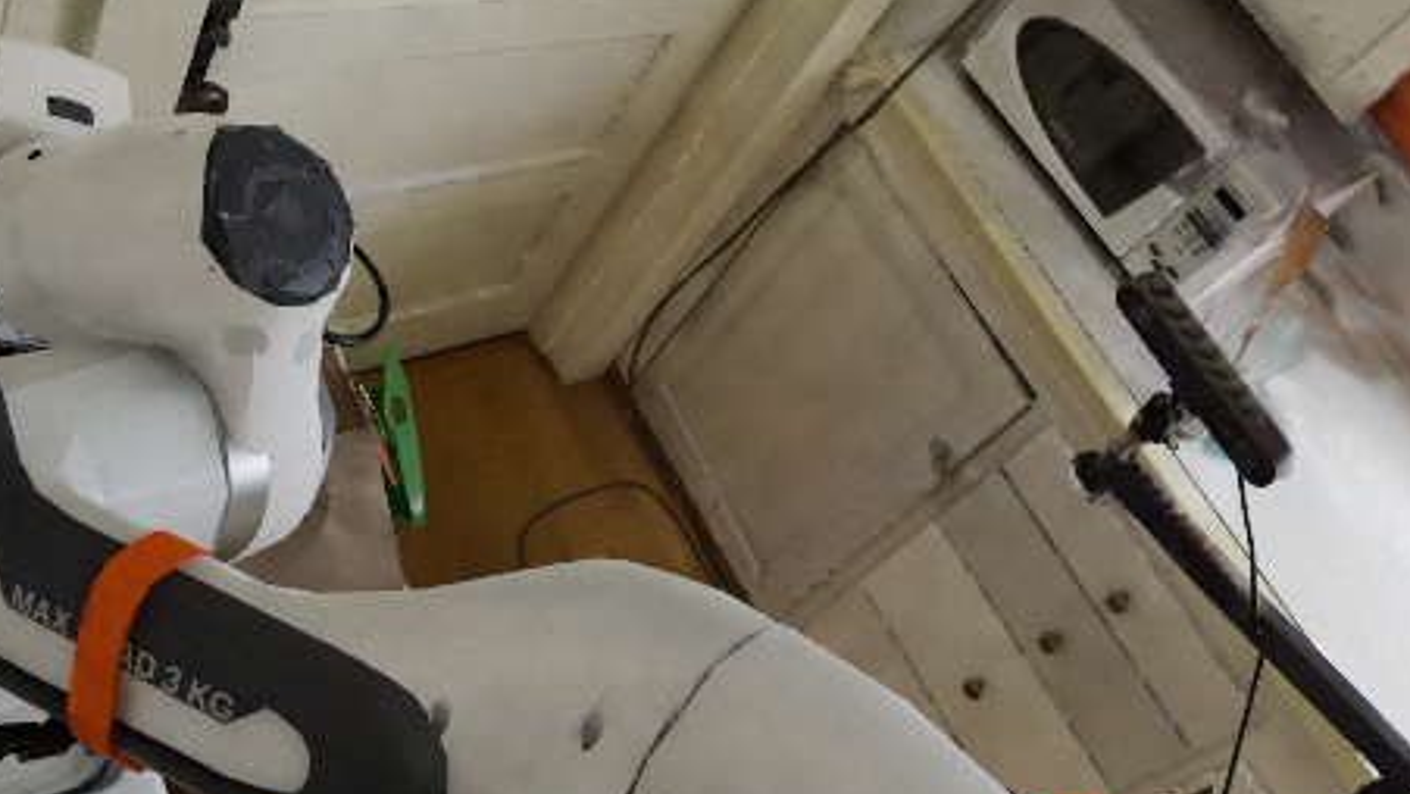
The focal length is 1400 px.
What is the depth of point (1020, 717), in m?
1.992
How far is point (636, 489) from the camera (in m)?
2.432
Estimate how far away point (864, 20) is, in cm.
188.9
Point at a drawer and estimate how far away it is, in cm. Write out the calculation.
Position in the image: (1108, 729)
Endpoints: (968, 494), (1155, 771)
Apparent span = sqrt((1155 - 968)^2 + (771 - 494)^2) = 334 px
Actual span ≈ 43.1 cm
Distance from the camera = focal length * actual span / apparent span = 1400 * 43.1 / 334 = 180.7 cm
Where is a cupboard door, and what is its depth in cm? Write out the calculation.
Position in the image: (801, 345)
Endpoints: (722, 274), (913, 499)
Apparent span = sqrt((913 - 722)^2 + (499 - 274)^2) = 295 px
Actual span ≈ 48.6 cm
Distance from the camera = focal length * actual span / apparent span = 1400 * 48.6 / 295 = 230.6 cm
